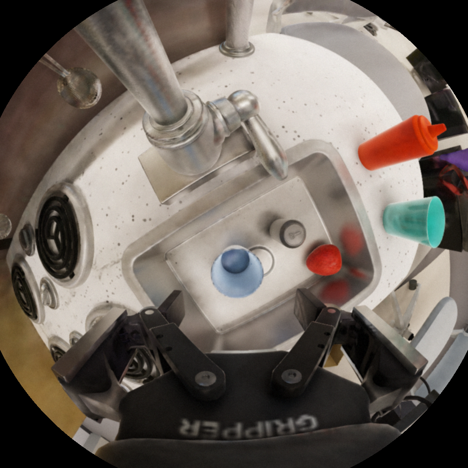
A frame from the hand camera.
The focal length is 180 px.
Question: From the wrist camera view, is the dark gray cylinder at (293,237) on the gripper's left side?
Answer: no

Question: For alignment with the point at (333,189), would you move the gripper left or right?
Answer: right

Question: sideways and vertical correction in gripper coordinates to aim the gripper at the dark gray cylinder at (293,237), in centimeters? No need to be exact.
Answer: right: 5 cm; up: 5 cm

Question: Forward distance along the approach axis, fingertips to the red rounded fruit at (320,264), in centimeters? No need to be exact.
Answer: roughly 5 cm

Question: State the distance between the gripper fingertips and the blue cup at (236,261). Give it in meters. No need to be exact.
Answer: roughly 0.08 m

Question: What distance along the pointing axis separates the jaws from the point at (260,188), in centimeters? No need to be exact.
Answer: roughly 5 cm

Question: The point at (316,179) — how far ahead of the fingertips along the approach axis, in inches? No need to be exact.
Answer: roughly 2 in

